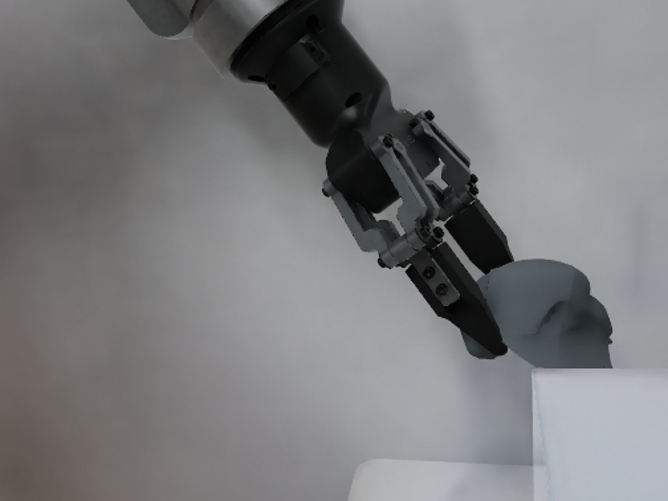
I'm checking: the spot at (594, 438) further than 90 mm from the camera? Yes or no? Yes
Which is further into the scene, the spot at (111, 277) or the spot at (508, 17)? The spot at (111, 277)
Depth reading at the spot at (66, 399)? 669 mm
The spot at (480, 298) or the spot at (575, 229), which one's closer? The spot at (480, 298)
